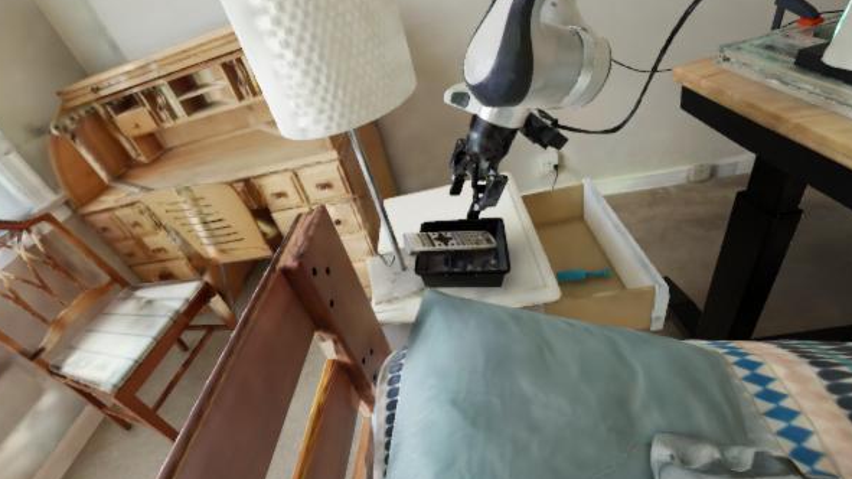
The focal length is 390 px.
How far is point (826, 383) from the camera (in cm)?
52.4
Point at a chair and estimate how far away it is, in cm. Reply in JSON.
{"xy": [121, 352], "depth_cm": 128.3}
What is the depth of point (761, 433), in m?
0.498
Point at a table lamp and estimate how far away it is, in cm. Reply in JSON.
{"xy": [336, 54], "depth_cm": 44.7}
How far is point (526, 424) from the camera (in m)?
0.485
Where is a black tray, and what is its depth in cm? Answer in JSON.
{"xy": [487, 279], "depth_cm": 70.0}
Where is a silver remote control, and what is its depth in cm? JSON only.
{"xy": [421, 247], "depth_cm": 73.0}
